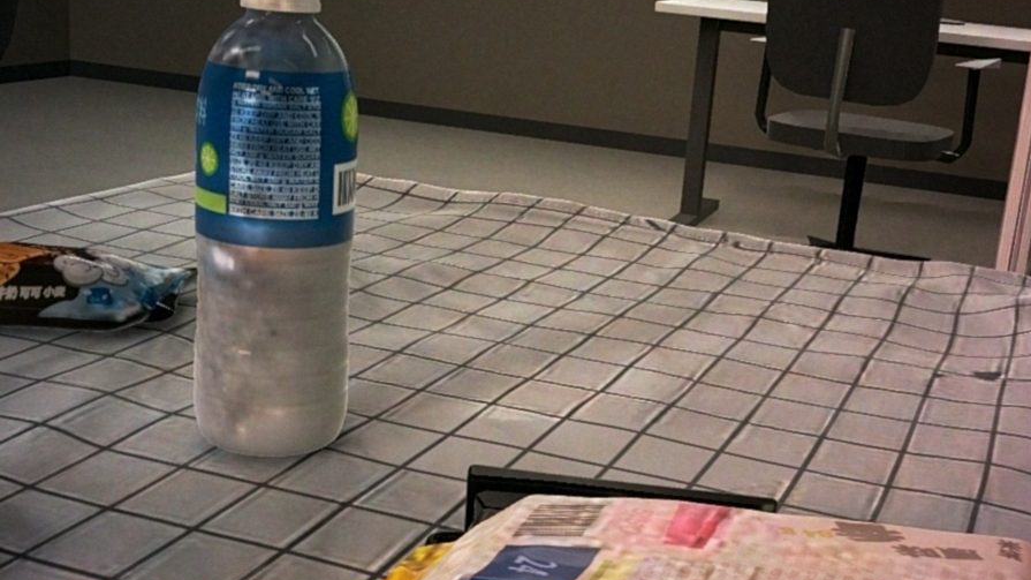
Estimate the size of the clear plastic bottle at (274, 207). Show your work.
Actual span ≈ 17.9 cm
Endpoints: (271, 456), (278, 11)
Apparent span = √((278 − 271)² + (456 − 11)²) = 445 px
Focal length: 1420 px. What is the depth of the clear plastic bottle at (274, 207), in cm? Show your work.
Depth = focal length × actual span ÷ apparent span = 1420 × 17.9 ÷ 445 = 57.1 cm
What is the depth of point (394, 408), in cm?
67.1
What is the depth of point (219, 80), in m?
0.55
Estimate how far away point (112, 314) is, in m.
0.73
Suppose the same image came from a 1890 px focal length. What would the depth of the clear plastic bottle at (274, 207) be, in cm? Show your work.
Depth = focal length × actual span ÷ apparent span = 1890 × 17.9 ÷ 445 = 76.0 cm
